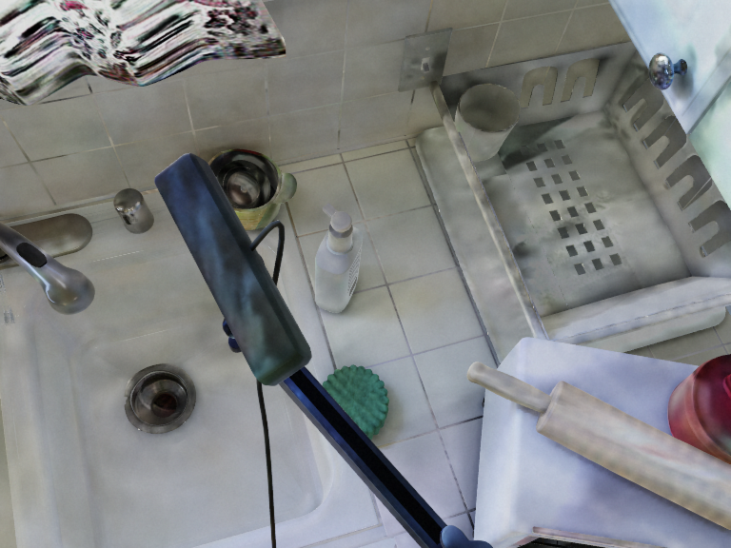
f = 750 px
whats closer to the camera the white soap dispenser bottle at (x=334, y=269) or the dish rack at (x=686, y=279)
Tell me briefly.

That would be the white soap dispenser bottle.

does the spot at pixel (x=400, y=437) sit closer to the lens than the faucet at (x=66, y=284) does
Yes or no?

no

From where this photo was taken, how far away is the spot at pixel (x=328, y=372)? Tell me briefly.

104.0 centimetres or so.

Compare the spot at pixel (x=553, y=91) with the rolling pin at (x=666, y=469): which one is closer to the camera? Tell me briefly.

The closer one is the rolling pin at (x=666, y=469).

Measure the dish rack at (x=686, y=279) to the faucet at (x=66, y=284), straight line. Tell me briefly.

Somewhere around 85.3 centimetres.

Which sits closer to the camera, the spot at pixel (x=276, y=466) or the spot at pixel (x=385, y=431), in this frame? Tell me briefly.

The spot at pixel (x=385, y=431), by the look of it.

